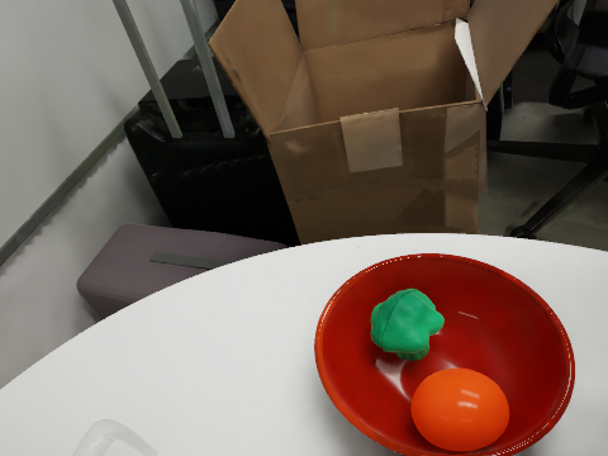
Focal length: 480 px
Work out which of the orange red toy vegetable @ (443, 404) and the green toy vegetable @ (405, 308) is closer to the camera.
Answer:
the orange red toy vegetable
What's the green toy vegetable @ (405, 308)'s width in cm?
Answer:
about 4.5 cm
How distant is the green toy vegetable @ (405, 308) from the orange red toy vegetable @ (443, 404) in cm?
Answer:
about 6.9 cm
